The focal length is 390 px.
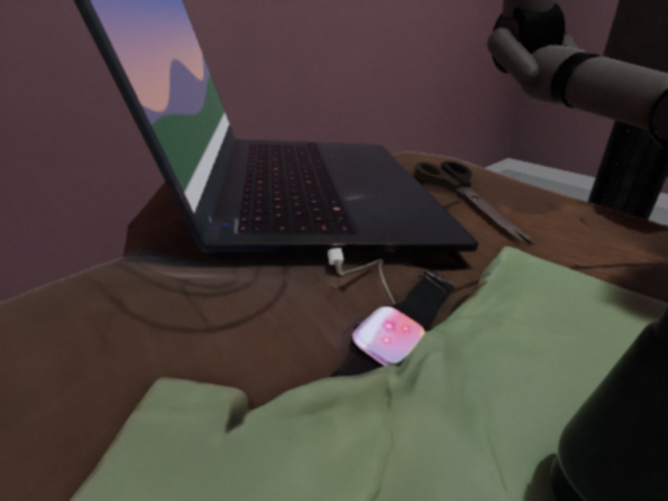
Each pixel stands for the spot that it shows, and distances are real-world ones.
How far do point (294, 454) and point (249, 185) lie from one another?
28.5cm

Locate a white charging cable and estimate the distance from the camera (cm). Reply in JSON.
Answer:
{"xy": [337, 255], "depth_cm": 30.0}

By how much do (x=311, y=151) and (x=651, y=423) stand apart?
46.9 centimetres

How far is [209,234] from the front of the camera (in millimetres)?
303

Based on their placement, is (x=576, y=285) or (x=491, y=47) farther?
(x=491, y=47)

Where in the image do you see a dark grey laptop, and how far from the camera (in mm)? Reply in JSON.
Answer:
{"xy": [161, 59], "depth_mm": 313}

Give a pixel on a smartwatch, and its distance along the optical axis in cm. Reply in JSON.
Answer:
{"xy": [411, 320], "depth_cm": 25.0}

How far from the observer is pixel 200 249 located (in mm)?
291

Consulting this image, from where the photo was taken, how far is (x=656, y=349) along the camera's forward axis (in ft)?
0.422

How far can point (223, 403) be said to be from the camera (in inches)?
7.22

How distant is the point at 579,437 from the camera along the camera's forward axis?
0.159 meters

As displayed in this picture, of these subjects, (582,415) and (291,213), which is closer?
(582,415)

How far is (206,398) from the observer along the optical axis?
183mm

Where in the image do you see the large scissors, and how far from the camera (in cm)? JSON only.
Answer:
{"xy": [450, 174], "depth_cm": 50.3}

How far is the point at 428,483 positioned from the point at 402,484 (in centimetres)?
1.3

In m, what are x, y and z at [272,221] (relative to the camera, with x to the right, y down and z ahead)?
(-0.054, -0.025, 0.333)

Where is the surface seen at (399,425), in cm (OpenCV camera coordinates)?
(3.4, 9.1, 20.0)

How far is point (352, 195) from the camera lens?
403 mm

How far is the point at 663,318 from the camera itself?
13.0 cm

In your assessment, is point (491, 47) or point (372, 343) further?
point (491, 47)

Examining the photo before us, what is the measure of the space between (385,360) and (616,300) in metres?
0.202
